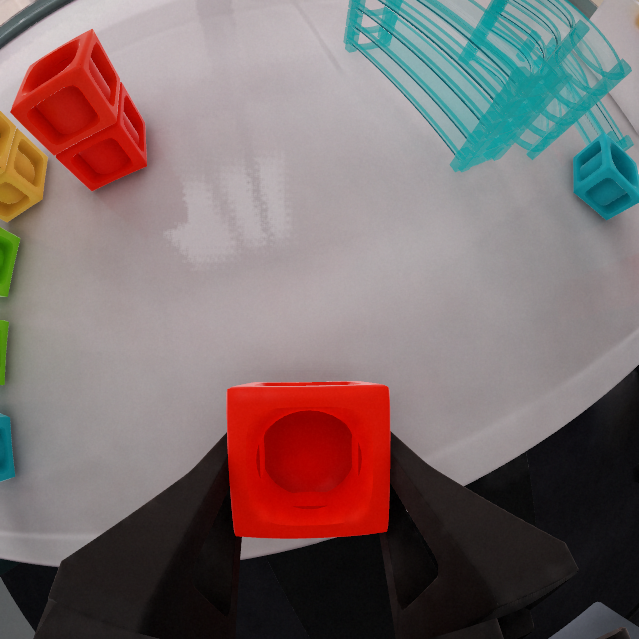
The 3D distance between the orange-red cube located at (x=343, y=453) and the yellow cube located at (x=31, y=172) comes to 27.0 centimetres.
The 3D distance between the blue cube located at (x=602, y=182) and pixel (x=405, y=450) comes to 24.8 centimetres.
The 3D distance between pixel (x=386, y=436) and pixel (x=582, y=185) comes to 24.3 centimetres.
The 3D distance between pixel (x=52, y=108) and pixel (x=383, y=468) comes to 20.6 centimetres.
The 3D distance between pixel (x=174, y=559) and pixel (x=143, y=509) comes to 1.6 centimetres.
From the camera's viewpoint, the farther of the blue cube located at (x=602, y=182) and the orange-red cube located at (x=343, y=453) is the blue cube.
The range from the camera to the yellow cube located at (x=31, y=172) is 14.9 centimetres.
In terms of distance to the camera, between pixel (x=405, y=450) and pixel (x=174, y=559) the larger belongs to pixel (x=405, y=450).
